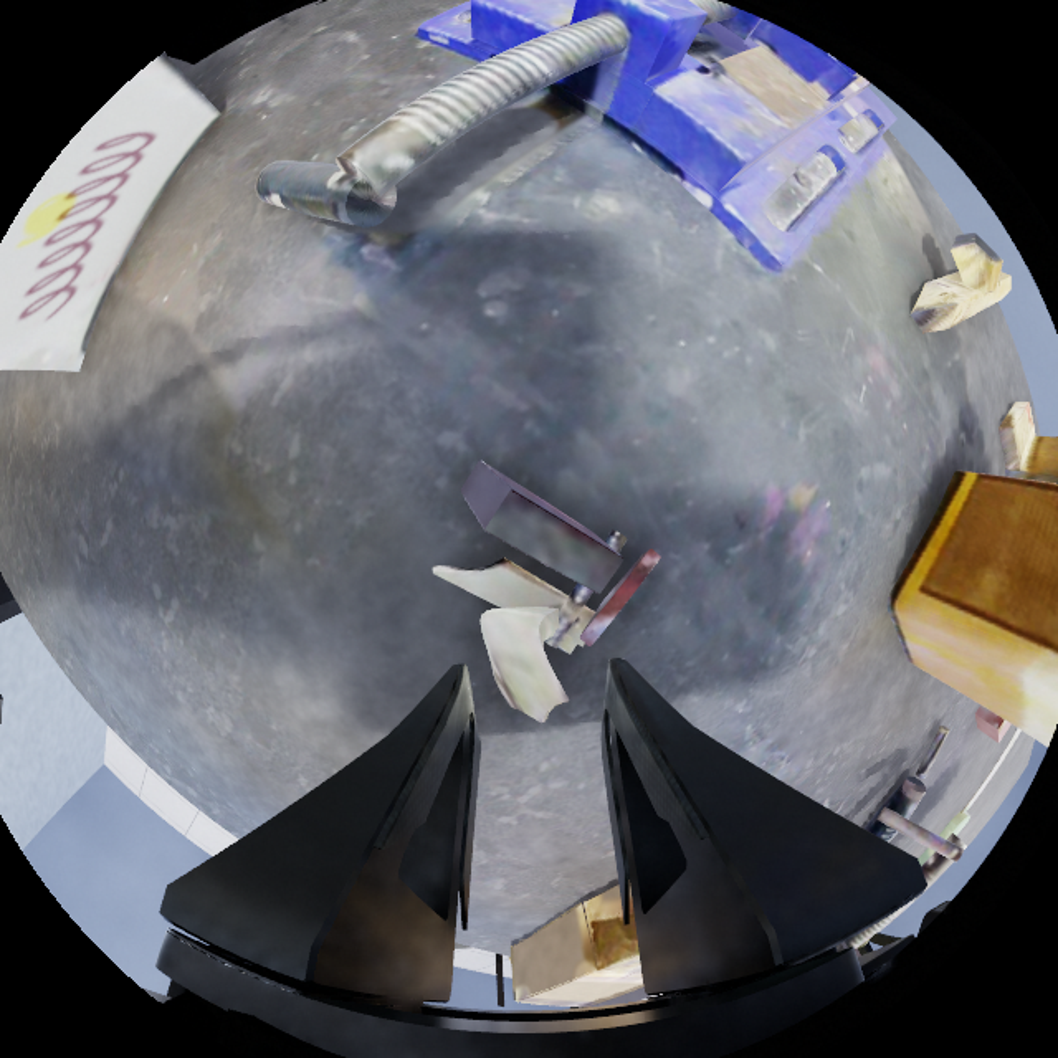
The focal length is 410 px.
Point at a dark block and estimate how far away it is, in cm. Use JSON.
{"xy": [524, 524], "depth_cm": 7.9}
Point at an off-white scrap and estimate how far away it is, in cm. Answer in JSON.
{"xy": [529, 680], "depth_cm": 9.6}
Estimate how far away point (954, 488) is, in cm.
11.4
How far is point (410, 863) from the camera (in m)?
0.064
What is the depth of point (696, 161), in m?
0.079
